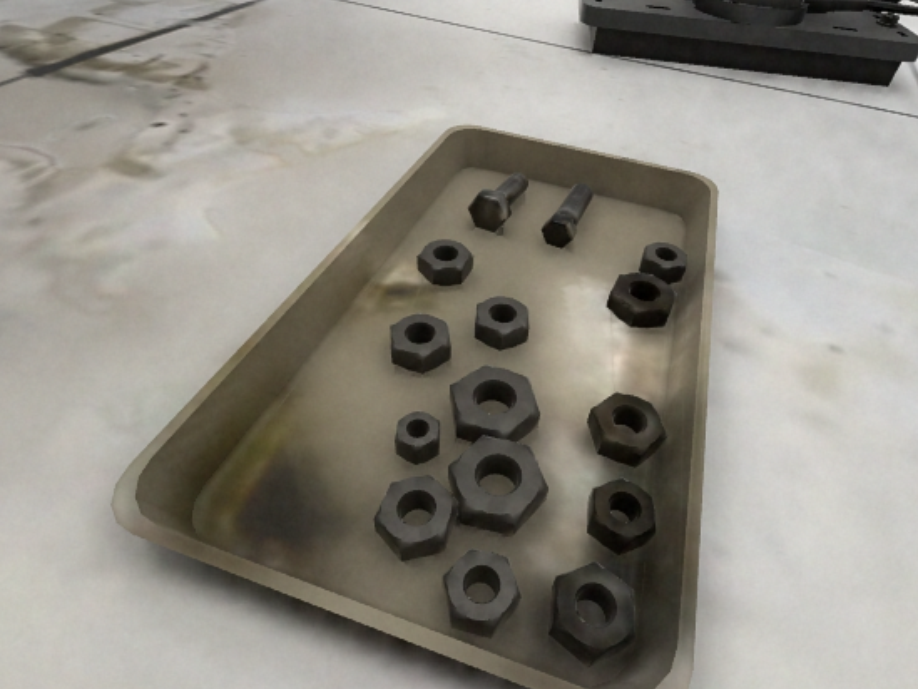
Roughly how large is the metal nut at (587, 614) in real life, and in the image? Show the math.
True size ≈ 1.4 cm
Endpoints: (550, 614), (635, 614)
Size in the image = 635 - 550 = 85 px
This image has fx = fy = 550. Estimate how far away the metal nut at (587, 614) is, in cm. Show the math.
Depth = focal length × true size / size in the image = 550 × 1.4 / 85 = 9.1 cm
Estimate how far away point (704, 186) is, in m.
0.189
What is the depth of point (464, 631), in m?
0.094
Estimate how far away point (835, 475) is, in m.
0.128
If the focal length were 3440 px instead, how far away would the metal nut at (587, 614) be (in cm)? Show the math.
Depth = focal length × true size / size in the image = 3440 × 1.4 / 85 = 56.7 cm
